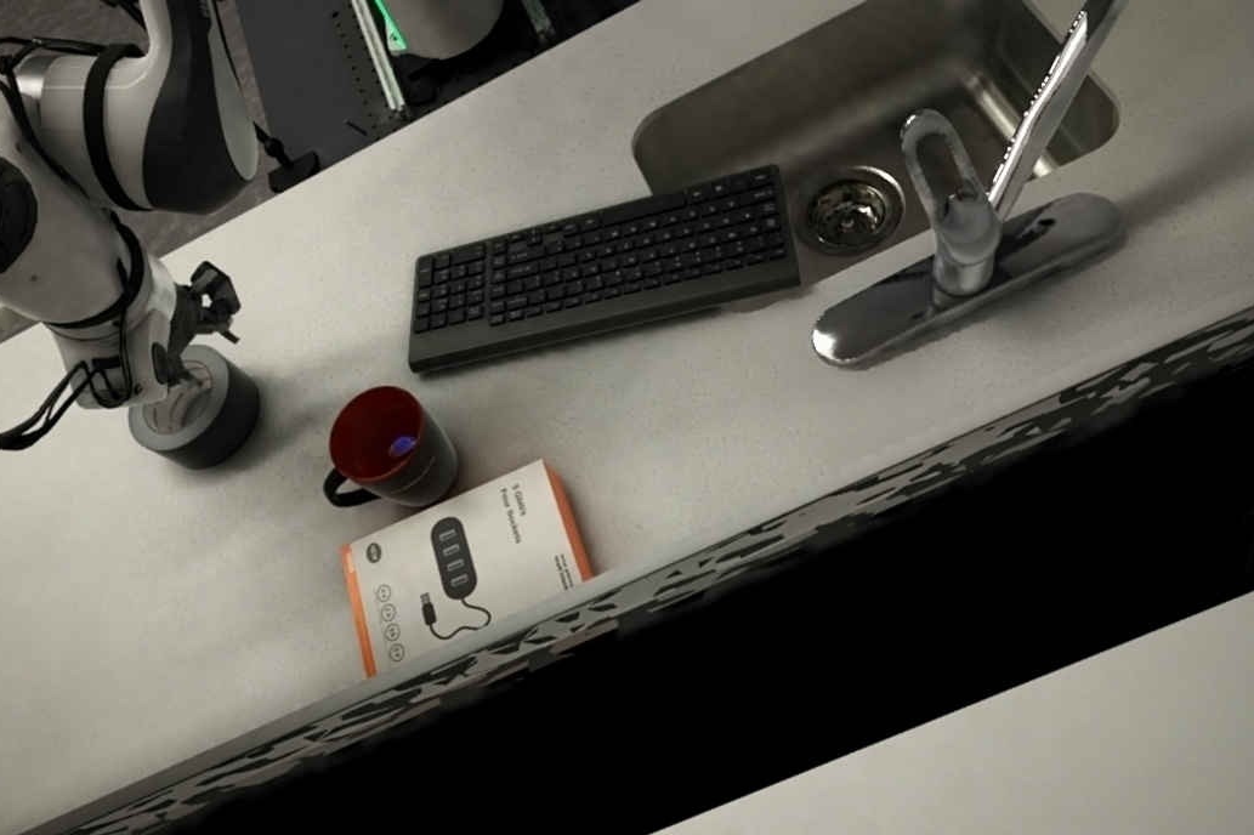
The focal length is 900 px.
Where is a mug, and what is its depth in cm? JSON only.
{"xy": [372, 410], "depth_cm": 78.4}
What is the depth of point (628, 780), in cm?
152.3
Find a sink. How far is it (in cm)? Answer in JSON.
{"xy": [863, 210], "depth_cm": 99.4}
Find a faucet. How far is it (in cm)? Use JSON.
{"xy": [1101, 26], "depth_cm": 62.4}
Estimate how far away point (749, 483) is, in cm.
72.5
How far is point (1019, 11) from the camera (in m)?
0.855
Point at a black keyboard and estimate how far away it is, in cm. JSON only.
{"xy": [458, 321], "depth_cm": 84.6}
